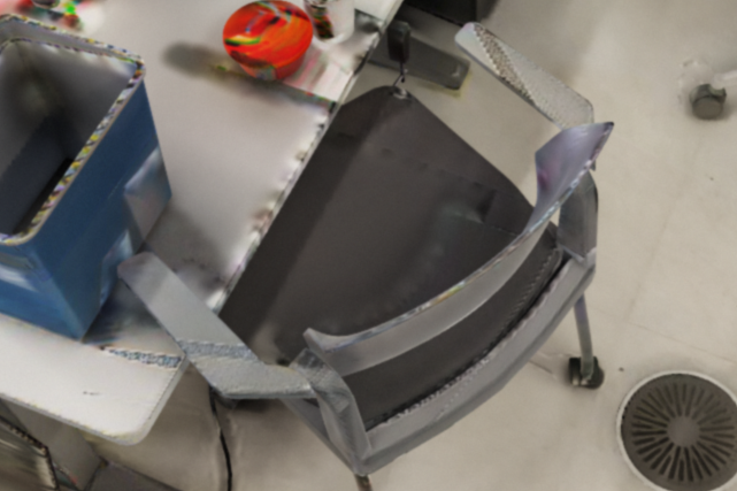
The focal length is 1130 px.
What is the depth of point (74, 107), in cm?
151.8
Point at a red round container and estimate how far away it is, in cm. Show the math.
Position in the image: (261, 27)
Edges: (241, 8), (300, 66)
Size in the image = sqrt((300 - 241)^2 + (66 - 8)^2) = 83 px
Physical size: about 12.7 cm
Distance = focal length * physical size / size in the image = 1130 * 12.7 / 83 = 172.9 cm
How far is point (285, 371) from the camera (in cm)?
138.0
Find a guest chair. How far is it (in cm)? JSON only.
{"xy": [400, 253], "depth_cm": 167.0}
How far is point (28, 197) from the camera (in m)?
1.567
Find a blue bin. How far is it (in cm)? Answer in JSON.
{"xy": [70, 208], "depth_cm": 132.8}
